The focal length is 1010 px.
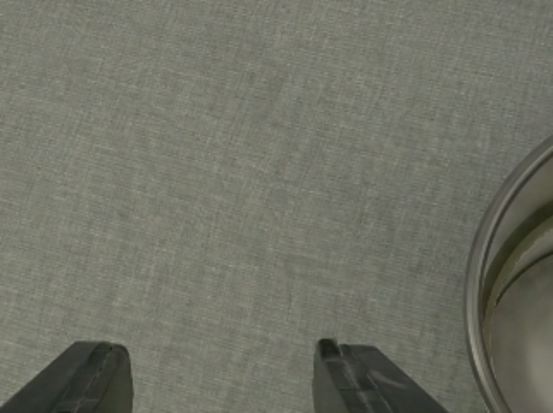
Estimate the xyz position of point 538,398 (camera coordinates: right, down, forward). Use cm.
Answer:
(6.4, 4.7, 25.1)

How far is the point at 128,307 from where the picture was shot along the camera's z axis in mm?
275

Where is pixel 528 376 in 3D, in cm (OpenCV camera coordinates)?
(6.2, 4.2, 25.3)

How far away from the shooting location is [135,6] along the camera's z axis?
0.299 metres

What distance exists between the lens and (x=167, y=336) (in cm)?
27.1

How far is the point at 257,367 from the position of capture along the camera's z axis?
26.6cm

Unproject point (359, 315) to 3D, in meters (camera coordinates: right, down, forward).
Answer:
(0.022, 0.029, 0.266)

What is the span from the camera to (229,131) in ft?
0.934

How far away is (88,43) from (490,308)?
14.5 centimetres

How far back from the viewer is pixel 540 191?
0.205m

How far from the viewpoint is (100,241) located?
28.1 centimetres

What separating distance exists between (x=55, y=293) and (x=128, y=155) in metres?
0.044

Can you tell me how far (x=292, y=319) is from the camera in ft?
0.880

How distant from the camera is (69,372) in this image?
0.421ft
